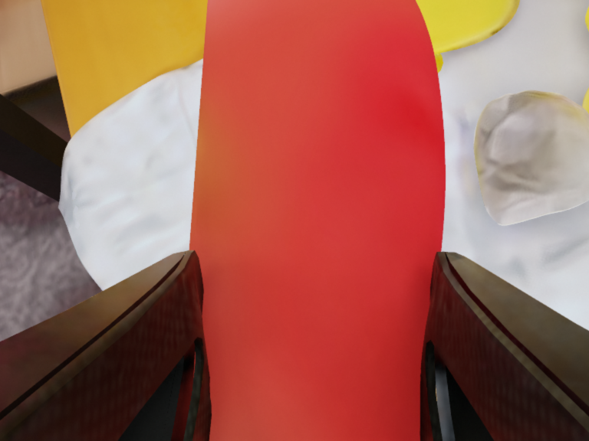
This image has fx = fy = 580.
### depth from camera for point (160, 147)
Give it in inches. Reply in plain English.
I'd say 11.2 inches.

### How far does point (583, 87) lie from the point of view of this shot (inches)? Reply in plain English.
It's about 9.9 inches away.

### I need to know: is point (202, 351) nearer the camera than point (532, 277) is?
Yep

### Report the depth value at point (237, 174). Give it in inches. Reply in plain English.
About 3.4 inches from the camera.

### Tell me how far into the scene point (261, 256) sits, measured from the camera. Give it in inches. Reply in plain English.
3.2 inches, roughly.

